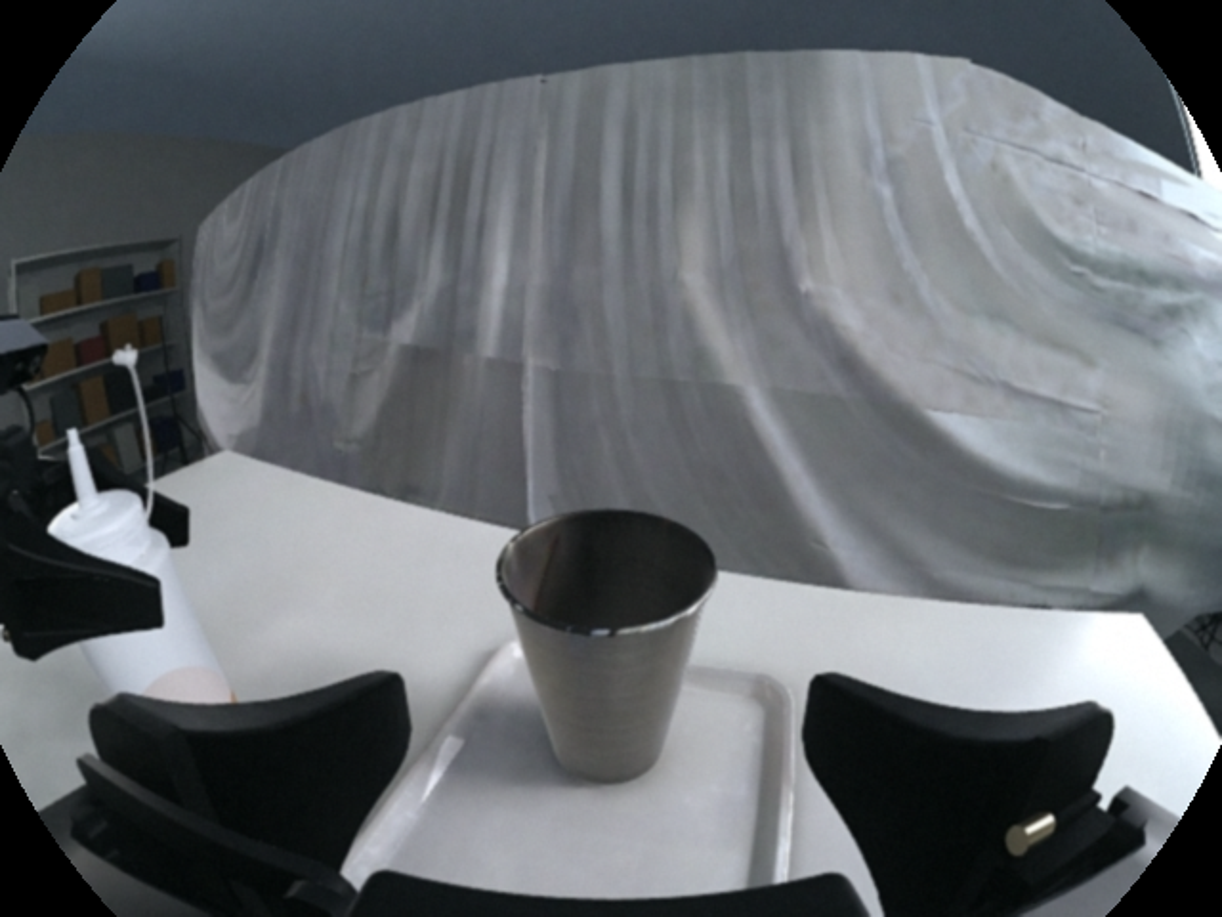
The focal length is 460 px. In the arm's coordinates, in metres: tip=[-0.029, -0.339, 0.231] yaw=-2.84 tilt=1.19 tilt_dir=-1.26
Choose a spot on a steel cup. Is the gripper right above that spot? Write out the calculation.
Steel cup: at (604, 709)
Where the gripper would land: (609, 881)
Offset right in the image ~ -0.002 m
Offset up in the image ~ 0.048 m
Image right, in the arm's axes = (cos(yaw), sin(yaw)) = (cos(-2.84), sin(-2.84)) = (-0.955, -0.297)
Image up, in the arm's axes = (-sin(yaw), cos(yaw)) = (0.297, -0.955)
Move = offset right * image right + offset up * image up = -0.002 * (-0.955, -0.297) + 0.048 * (0.297, -0.955) = (0.016, -0.045) m
Target = tip + move = (-0.029, -0.339) + (0.016, -0.045) = (-0.013, -0.384) m
Length of the move = sqrt(0.016**2 + (-0.045)**2) = 0.048 m
Lined up (within 0.02 m)? 0.048 >= 0.02, so no
